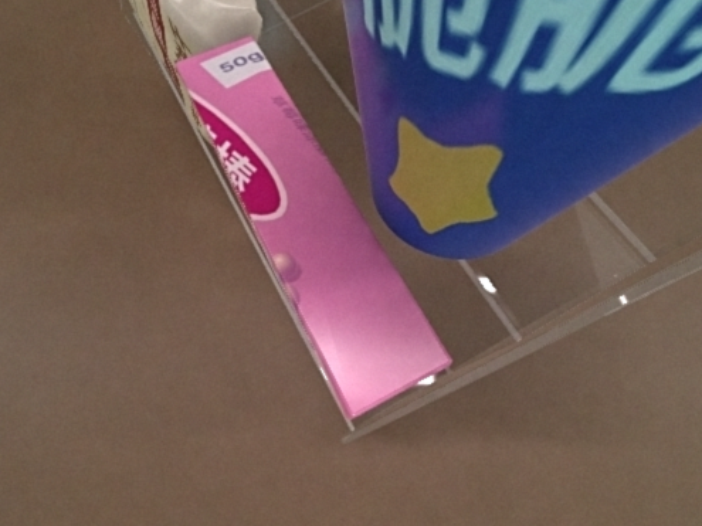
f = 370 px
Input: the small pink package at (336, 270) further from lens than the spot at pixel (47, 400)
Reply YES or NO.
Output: NO
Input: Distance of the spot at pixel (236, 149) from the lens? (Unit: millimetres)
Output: 122 mm
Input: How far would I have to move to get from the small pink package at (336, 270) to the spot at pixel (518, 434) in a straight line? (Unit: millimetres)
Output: 164 mm
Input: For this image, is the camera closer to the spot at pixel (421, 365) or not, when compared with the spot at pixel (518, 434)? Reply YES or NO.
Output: YES
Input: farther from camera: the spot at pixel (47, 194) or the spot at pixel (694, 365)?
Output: the spot at pixel (47, 194)
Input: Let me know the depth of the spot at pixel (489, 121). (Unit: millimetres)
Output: 53 mm
